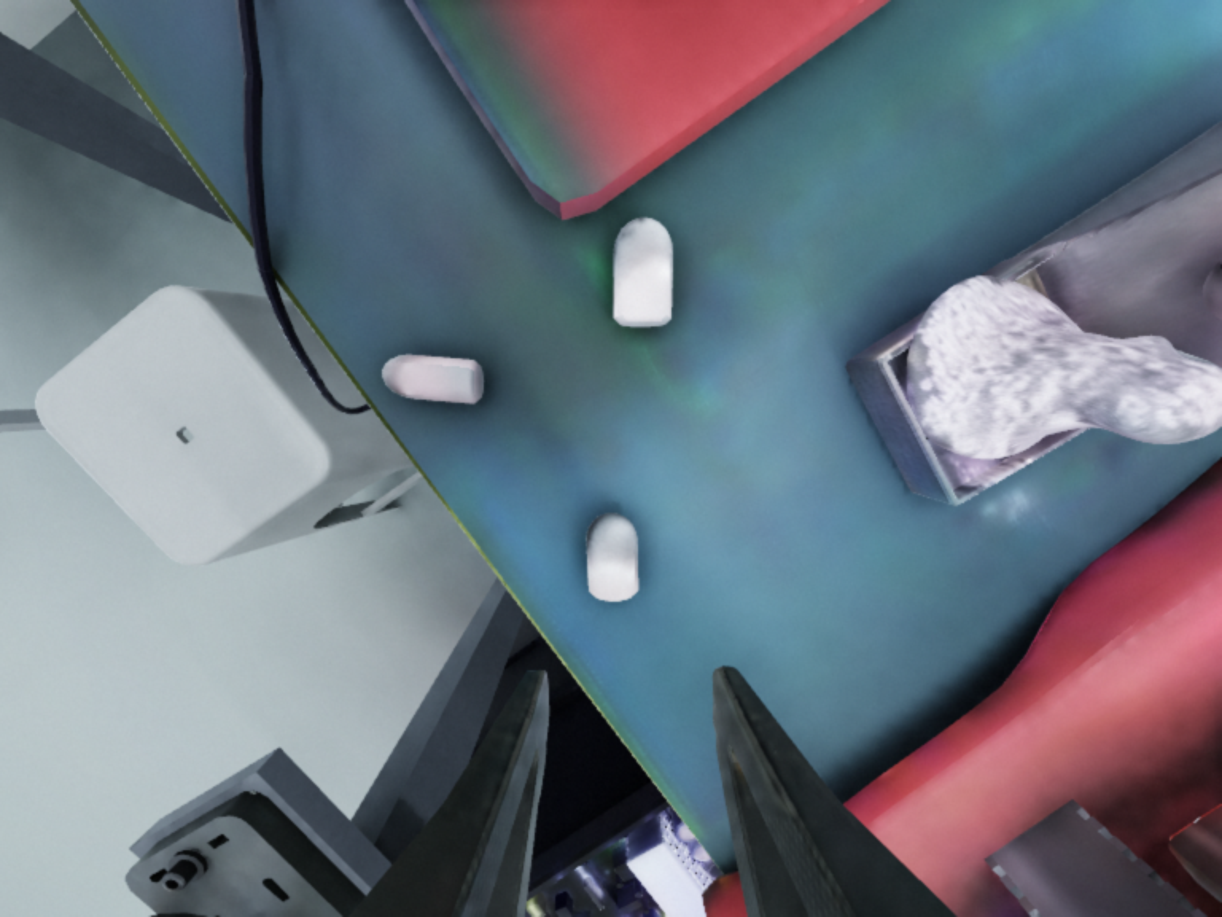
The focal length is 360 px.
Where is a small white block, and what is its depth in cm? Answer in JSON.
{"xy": [651, 274], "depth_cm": 12.2}
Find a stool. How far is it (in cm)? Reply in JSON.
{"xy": [236, 414], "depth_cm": 44.7}
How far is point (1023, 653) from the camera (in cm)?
16.6
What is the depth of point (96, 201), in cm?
80.9
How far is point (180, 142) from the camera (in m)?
0.13
